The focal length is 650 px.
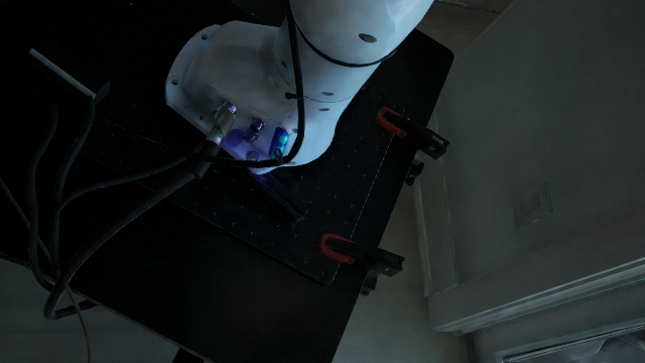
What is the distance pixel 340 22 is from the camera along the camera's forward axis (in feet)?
1.60

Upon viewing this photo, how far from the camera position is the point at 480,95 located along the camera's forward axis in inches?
63.55

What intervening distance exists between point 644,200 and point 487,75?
0.58 metres

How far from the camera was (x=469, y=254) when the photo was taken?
160.6cm

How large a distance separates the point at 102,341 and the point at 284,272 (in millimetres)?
793

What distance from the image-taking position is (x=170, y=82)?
80.3 centimetres

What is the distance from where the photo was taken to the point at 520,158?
1445 millimetres

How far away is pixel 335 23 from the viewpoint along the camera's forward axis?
0.49 metres

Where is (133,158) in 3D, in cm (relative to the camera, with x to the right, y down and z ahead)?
(-22.7, -2.7, 78.4)

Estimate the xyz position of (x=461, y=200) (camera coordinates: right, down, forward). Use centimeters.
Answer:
(35.2, 4.7, 165.9)

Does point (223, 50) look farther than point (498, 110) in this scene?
No

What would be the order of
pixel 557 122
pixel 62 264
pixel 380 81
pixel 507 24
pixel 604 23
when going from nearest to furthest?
pixel 62 264
pixel 380 81
pixel 604 23
pixel 557 122
pixel 507 24

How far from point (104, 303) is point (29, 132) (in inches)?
8.70

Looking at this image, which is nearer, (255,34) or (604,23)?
(255,34)

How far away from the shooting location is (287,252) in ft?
2.65

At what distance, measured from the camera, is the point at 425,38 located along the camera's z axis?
1.04 m

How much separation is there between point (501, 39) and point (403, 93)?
26.50 inches

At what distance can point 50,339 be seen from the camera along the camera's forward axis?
4.575 feet

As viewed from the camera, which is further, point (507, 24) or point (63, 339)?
point (507, 24)

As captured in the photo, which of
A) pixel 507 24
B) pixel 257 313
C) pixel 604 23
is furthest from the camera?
pixel 507 24

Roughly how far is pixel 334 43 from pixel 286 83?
0.20m

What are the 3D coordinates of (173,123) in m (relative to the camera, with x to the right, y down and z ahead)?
(-0.186, -0.073, 0.819)

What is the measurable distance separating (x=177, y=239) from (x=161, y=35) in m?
0.28
